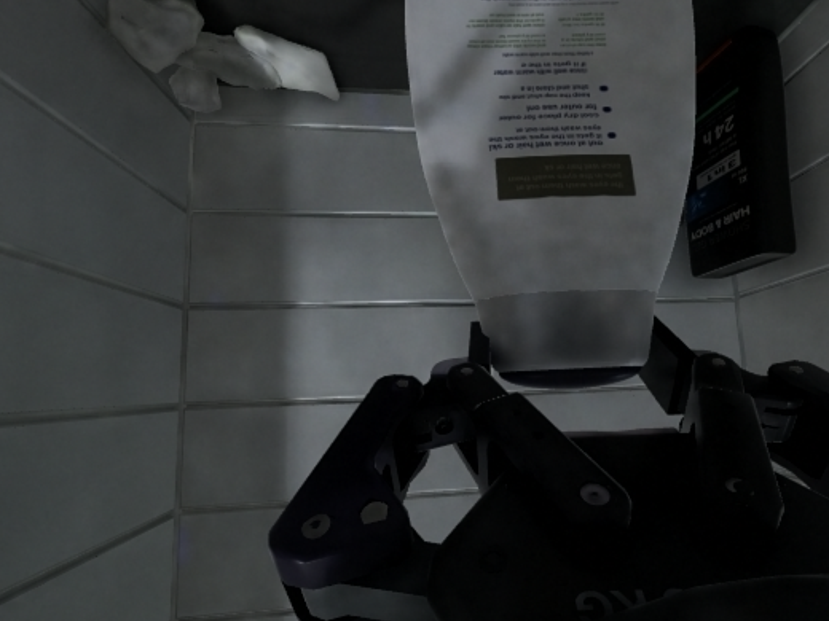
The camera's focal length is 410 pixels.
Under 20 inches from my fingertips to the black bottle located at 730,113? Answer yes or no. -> yes
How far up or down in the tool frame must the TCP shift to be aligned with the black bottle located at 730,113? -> up by 3.5 inches
